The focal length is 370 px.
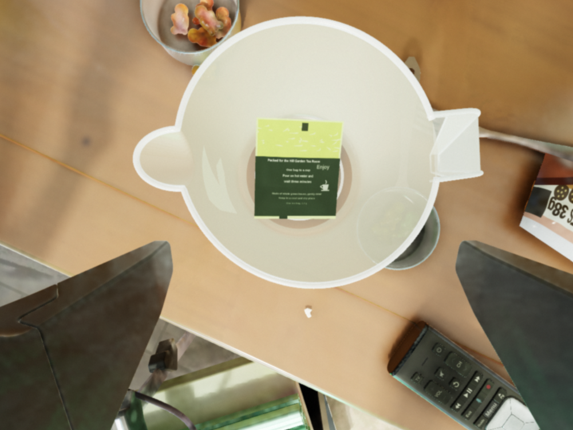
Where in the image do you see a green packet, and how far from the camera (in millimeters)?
[289, 175], 276 millimeters

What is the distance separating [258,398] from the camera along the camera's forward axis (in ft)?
1.341

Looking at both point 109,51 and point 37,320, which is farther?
point 109,51

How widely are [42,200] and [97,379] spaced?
28.2cm

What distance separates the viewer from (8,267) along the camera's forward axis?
119.2cm

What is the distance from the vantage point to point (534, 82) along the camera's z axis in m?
0.300

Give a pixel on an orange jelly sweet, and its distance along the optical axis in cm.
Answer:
(206, 20), 28.2 cm

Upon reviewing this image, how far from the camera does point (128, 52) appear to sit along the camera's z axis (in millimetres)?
300

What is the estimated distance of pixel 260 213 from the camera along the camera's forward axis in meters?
0.282

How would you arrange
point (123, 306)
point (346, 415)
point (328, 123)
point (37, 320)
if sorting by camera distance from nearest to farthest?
point (37, 320), point (123, 306), point (328, 123), point (346, 415)

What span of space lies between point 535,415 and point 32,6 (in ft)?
1.315

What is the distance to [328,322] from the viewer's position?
0.303m

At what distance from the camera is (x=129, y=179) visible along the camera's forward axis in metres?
0.301

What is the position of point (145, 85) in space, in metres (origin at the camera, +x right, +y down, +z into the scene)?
(-0.114, -0.106, 0.300)

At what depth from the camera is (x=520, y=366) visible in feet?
0.276

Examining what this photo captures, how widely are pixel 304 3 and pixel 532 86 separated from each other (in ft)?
0.650

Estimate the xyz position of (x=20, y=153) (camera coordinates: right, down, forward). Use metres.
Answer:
(-0.217, -0.050, 0.301)

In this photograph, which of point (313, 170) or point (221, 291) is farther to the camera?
point (221, 291)

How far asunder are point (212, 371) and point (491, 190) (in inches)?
13.43
